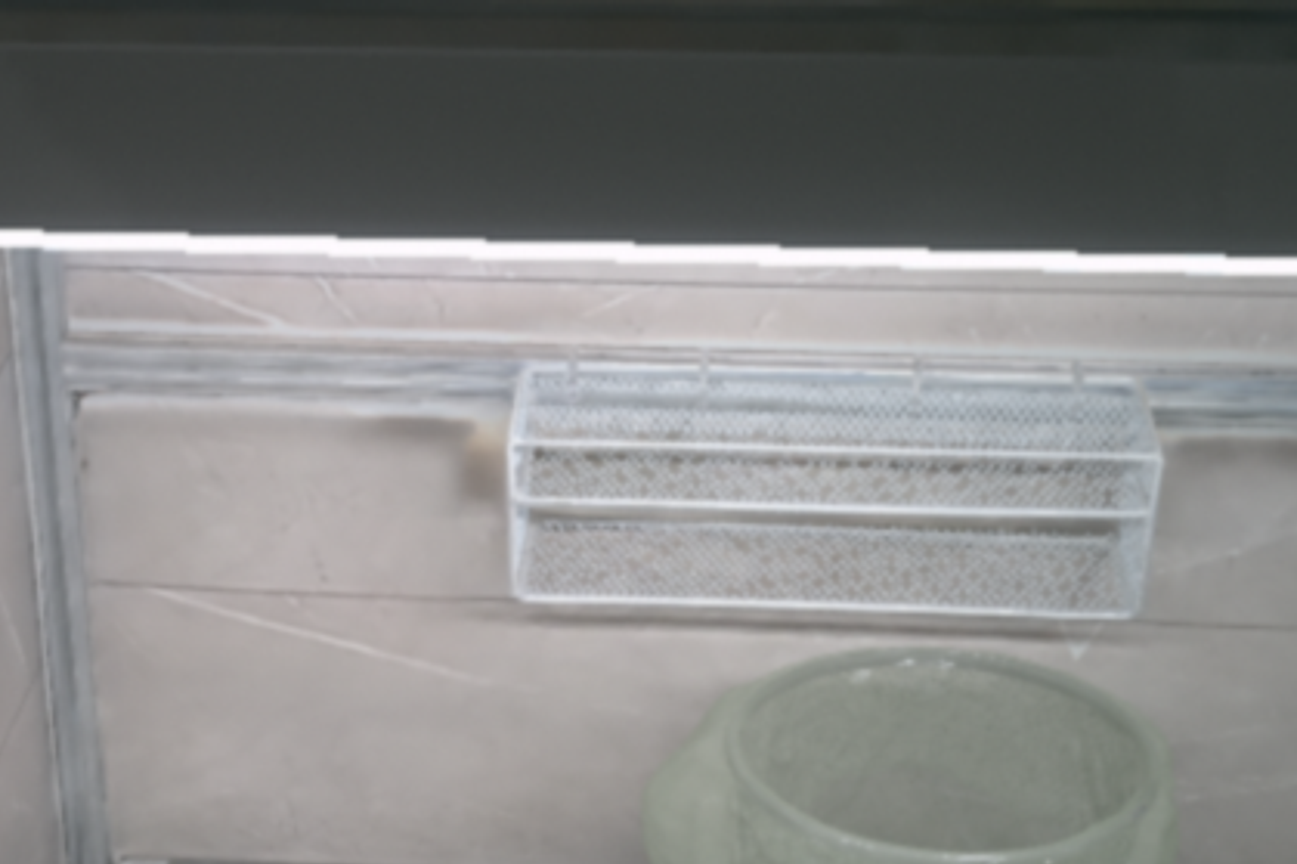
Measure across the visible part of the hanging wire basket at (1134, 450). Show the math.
Physical size ≈ 45.3 cm
Edges: (508, 494), (1160, 497)
Apparent size = sqrt((1160 - 508)^2 + (497 - 494)^2) = 652 px
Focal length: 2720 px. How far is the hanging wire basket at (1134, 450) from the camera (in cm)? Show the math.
Depth = focal length * physical size / apparent size = 2720 * 45.3 / 652 = 189.0 cm
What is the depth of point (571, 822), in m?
2.128
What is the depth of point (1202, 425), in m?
1.908
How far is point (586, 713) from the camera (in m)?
2.086
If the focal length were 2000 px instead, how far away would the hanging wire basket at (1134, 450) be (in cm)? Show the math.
Depth = focal length * physical size / apparent size = 2000 * 45.3 / 652 = 139.0 cm
